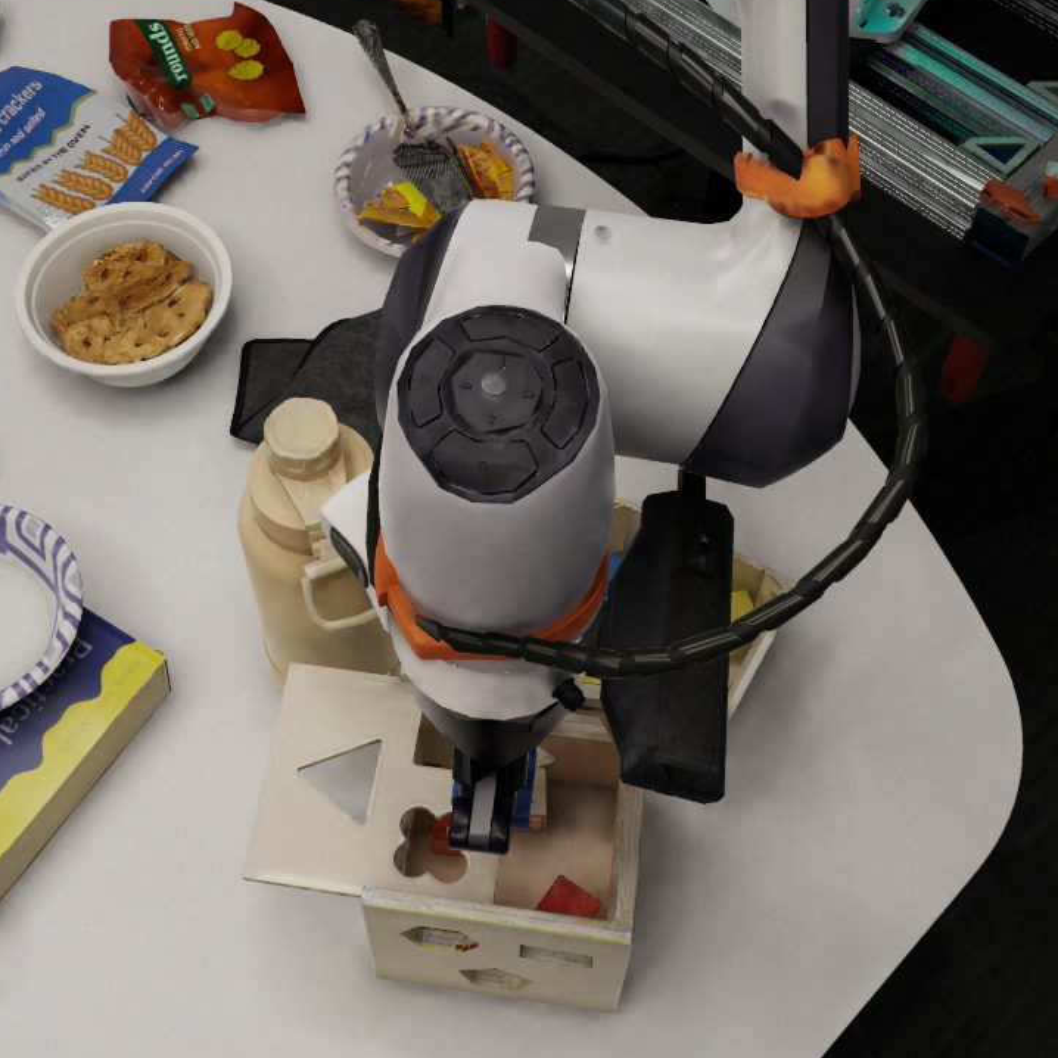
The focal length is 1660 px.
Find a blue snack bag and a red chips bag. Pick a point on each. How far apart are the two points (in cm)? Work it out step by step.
Blue snack bag: pixel (41, 164), depth ~ 128.8 cm
Red chips bag: pixel (263, 86), depth ~ 132.6 cm
Gap in the image plane ~ 18.2 cm
Depth gap = 132.6 - 128.8 = 3.8 cm
Total distance = sqrt(gap in the image plane**2 + depth gap**2) = sqrt(18.2**2 + 3.8**2) = 18.6 cm
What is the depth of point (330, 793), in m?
1.030
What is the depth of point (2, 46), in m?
1.399
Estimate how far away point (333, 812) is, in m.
0.887
